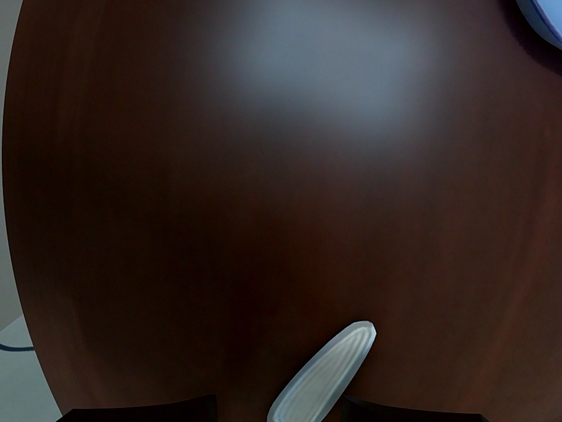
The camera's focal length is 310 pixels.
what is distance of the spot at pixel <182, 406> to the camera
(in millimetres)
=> 81 mm.
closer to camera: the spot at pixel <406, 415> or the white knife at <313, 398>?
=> The spot at pixel <406, 415>.
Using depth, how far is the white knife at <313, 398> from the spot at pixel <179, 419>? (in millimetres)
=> 68 mm.
